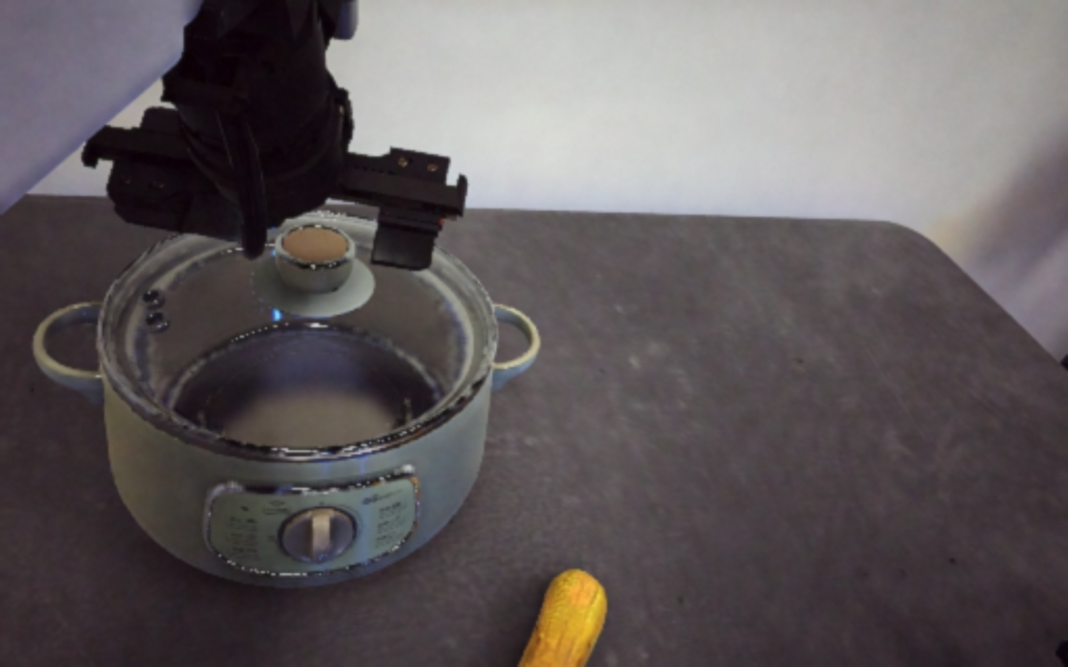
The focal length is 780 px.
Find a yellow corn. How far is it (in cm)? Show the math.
Position in the image: (560, 622)
Endpoints: (540, 614), (598, 636)
Apparent size = √((598 - 540)² + (636 - 614)²) = 62 px
Physical size ≈ 3.7 cm
Distance from the camera = focal length × physical size / apparent size = 780 × 3.7 / 62 = 46.5 cm
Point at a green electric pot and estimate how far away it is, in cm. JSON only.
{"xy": [213, 517], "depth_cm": 41.9}
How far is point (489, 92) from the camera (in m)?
0.818
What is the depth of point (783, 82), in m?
0.900
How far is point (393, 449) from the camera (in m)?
0.425
